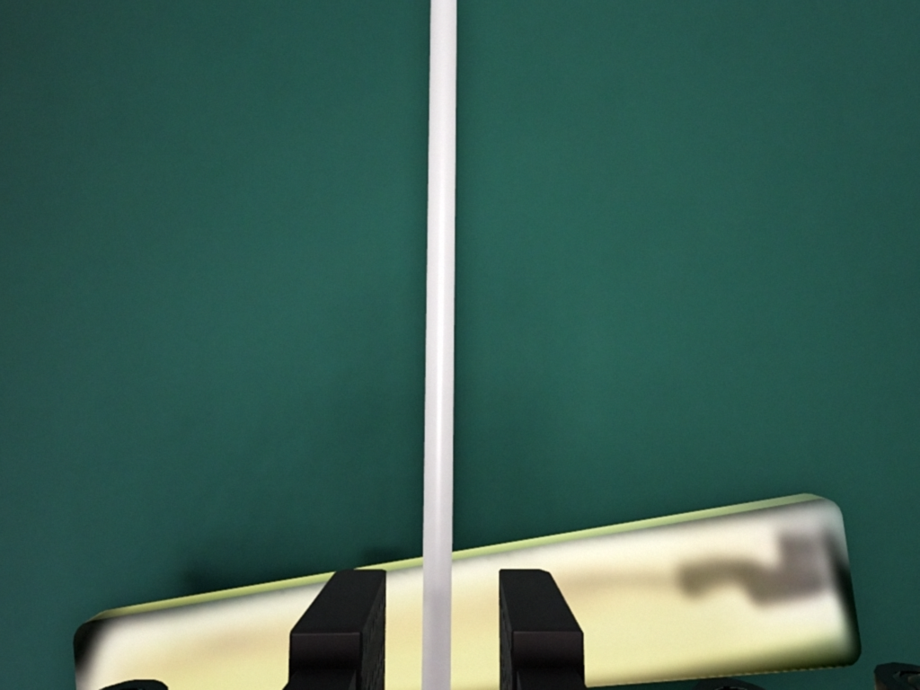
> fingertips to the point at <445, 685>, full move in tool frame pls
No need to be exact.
0 cm right, 1 cm down, 1 cm forward
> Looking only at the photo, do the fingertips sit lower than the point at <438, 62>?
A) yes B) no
A)
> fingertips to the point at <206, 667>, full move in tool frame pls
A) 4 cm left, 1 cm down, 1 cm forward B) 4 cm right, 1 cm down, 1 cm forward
A)
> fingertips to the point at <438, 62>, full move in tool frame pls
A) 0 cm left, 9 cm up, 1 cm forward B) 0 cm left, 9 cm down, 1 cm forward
A)
